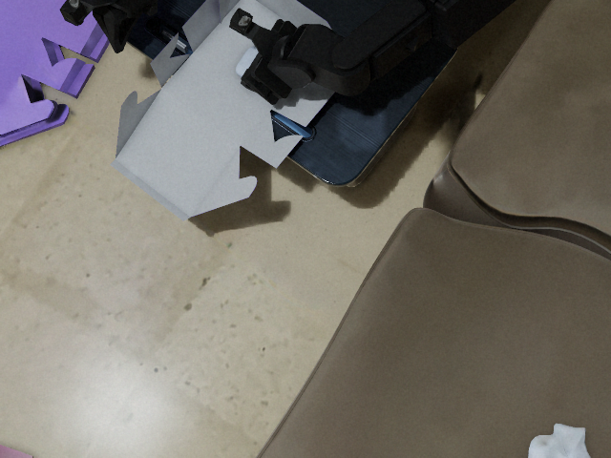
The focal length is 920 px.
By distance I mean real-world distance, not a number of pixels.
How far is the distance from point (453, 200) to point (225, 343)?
0.556m

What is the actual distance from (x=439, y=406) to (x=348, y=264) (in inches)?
23.20

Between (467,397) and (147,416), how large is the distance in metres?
0.675

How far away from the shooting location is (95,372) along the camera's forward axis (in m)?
1.552

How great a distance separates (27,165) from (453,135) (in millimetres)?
765

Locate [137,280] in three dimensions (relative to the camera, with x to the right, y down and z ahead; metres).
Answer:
(-0.289, 0.088, 1.592)

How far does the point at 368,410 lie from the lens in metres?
1.060

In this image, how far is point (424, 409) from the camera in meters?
1.050

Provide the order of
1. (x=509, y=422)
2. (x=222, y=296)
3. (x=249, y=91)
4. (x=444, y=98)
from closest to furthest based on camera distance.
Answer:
(x=509, y=422) → (x=249, y=91) → (x=222, y=296) → (x=444, y=98)

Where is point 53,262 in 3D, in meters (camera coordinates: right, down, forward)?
(-0.433, 0.058, 1.592)

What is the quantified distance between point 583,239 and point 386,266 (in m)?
0.244

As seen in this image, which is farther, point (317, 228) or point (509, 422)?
point (317, 228)

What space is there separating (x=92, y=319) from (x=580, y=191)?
0.853 meters

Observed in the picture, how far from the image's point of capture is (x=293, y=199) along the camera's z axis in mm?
1638

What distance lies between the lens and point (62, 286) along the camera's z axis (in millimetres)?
1583

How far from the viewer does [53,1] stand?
5.484 ft

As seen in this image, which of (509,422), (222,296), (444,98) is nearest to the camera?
(509,422)

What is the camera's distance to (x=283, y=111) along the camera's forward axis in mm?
1443

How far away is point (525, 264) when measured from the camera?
110.7 centimetres

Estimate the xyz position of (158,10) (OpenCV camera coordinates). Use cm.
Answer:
(-23.9, -35.6, 150.8)

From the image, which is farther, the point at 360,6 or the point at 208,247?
the point at 208,247

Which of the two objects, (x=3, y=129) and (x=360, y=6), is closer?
(x=360, y=6)

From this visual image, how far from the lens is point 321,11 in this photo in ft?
4.923
